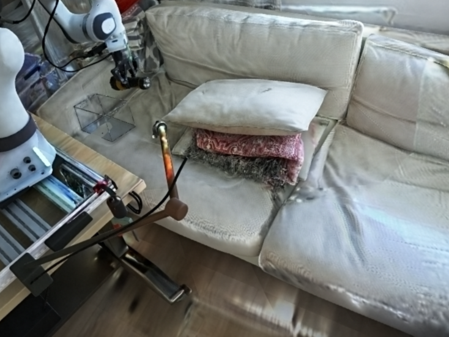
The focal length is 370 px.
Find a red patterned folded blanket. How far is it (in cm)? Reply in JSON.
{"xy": [287, 157], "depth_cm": 125.5}
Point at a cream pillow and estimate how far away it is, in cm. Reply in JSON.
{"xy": [274, 117], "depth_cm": 126.8}
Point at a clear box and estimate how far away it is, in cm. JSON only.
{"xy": [114, 112], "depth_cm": 156.2}
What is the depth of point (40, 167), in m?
0.999
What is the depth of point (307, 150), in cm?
137.9
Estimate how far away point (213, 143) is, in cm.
140.1
